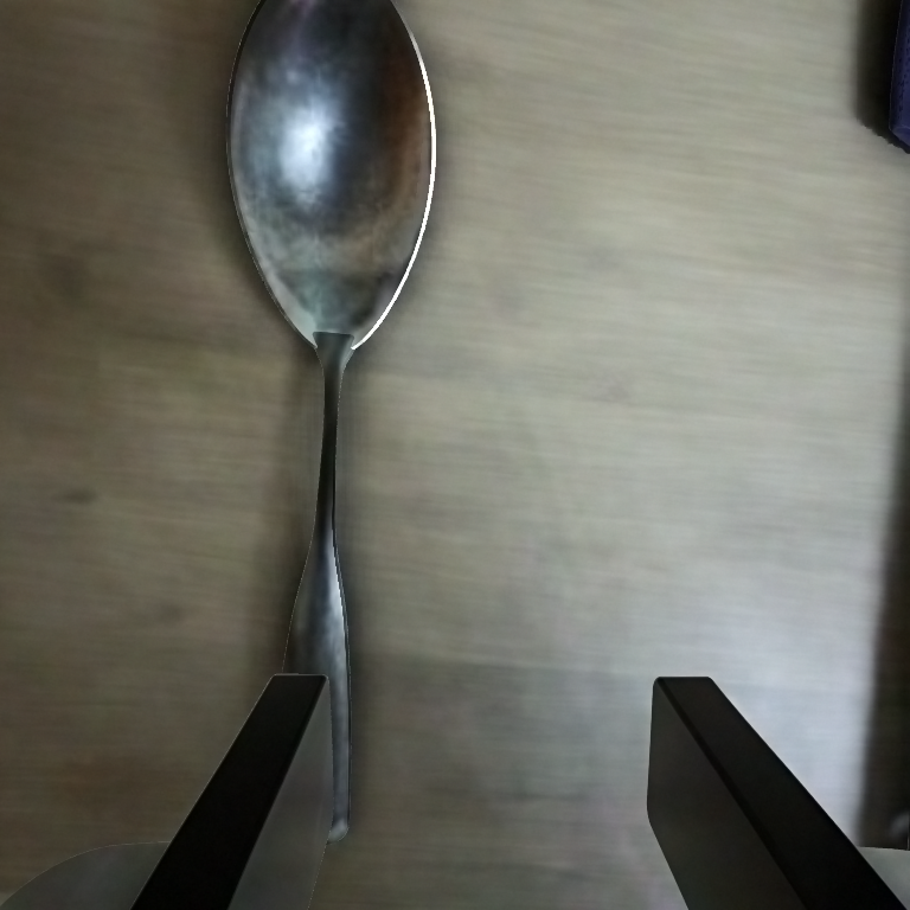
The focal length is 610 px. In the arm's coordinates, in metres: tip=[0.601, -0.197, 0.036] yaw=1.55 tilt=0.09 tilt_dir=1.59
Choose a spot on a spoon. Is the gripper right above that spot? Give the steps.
Spoon: at (316, 242)
Going straight down, the gripper lands at: (449, 579)
Offset right in the picture ≈ -0.029 m
Offset up in the picture ≈ 0.076 m
Picture right, in the arm's axes = (cos(yaw), sin(yaw)) = (cos(1.55), sin(1.55)) = (0.021, 1.000)
Picture up, in the arm's axes = (-sin(yaw), cos(yaw)) = (-1.000, 0.021)
Move = offset right × picture right + offset up × picture up = -0.029 × (0.021, 1.000) + 0.076 × (-1.000, 0.021) = (-0.077, -0.027) m
Target = tip + move = (0.601, -0.197) + (-0.077, -0.027) = (0.524, -0.224) m
Length of the move = √((-0.077)² + (-0.027)²) = 0.082 m
Lined up (within 0.02 m)? 0.082 ≥ 0.02, so no
